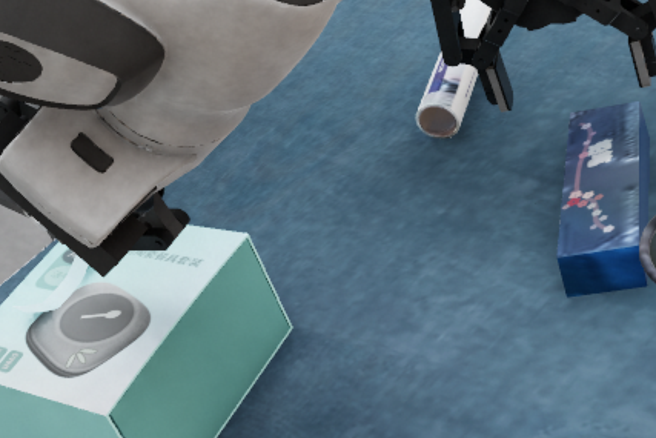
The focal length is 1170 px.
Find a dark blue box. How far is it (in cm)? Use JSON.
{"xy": [619, 151], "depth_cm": 81.9}
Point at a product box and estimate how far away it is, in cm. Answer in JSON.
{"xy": [157, 384], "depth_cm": 74.7}
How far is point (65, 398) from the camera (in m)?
0.740
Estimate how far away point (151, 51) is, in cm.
48.5
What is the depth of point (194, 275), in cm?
78.8
